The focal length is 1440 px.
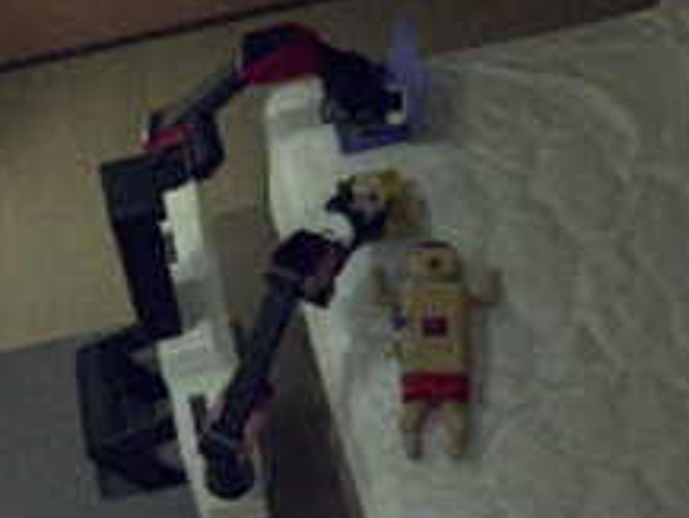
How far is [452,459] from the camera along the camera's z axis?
2.581m

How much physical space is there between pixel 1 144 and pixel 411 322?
1562mm

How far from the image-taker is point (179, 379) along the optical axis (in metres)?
2.695

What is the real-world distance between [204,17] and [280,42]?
57.32 inches

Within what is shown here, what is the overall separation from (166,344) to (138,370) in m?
0.353

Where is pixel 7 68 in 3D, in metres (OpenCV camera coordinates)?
(-0.914, -0.517, 3.890)

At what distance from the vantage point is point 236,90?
2.632 metres

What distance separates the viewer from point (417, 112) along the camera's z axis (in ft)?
9.583

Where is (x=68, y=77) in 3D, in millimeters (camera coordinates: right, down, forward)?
(-749, -491, 3884)

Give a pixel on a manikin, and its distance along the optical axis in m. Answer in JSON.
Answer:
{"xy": [430, 376], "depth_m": 2.611}

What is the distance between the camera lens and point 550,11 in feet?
12.965

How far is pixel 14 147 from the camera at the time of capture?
376.1 centimetres

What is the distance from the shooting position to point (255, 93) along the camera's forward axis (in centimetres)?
383.1

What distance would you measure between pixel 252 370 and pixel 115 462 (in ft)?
1.901

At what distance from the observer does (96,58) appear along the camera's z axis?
391.7 cm
